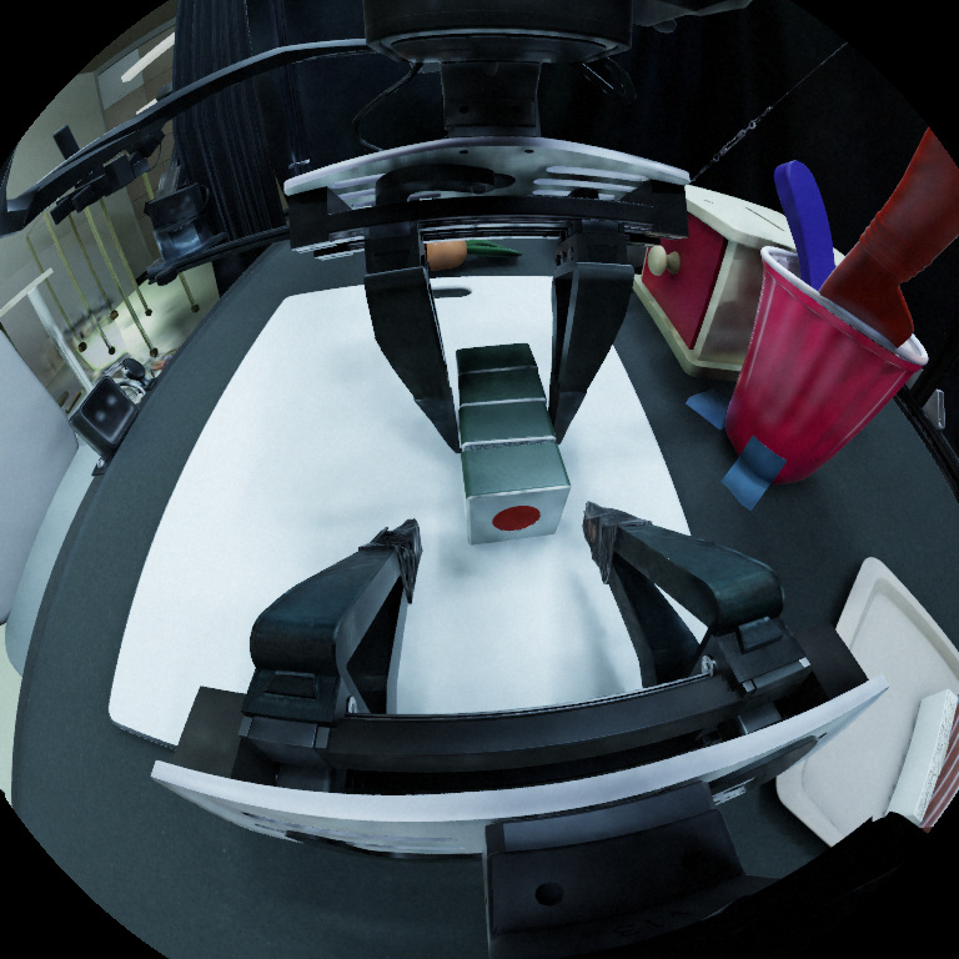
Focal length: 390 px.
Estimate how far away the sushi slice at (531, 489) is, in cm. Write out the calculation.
Actual size ≈ 3.8 cm
Endpoints: (463, 498), (570, 485)
Size in pixels = √((570 − 463)² + (498 − 485)²) = 108 px
Depth = focal length × actual size / size in pixels = 390 × 3.8 / 108 = 13.7 cm
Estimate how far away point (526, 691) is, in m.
0.126
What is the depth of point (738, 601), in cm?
6.7
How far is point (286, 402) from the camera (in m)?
0.222
